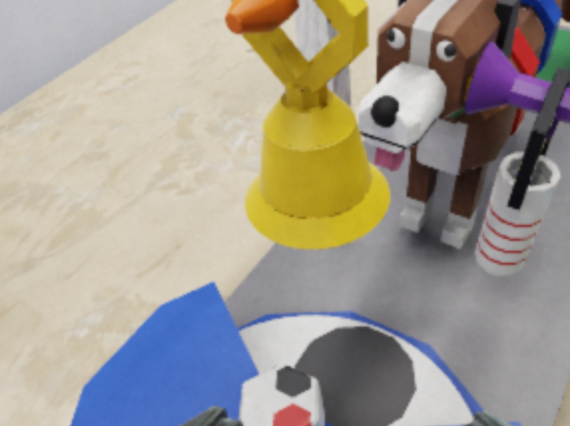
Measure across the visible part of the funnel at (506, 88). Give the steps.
Physical span ≈ 2.4 cm
Edge pixels: (474, 75), (541, 103)
Apparent span = √((541 - 474)² + (103 - 75)²) = 73 px
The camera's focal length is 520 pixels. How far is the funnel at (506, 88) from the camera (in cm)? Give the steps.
Depth = focal length × physical span / apparent span = 520 × 2.4 / 73 = 17.1 cm
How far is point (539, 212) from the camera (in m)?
0.20
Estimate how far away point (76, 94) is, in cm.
45.1
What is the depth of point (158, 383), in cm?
20.8
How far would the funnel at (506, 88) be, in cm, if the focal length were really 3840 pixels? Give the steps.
Depth = focal length × physical span / apparent span = 3840 × 2.4 / 73 = 126.2 cm
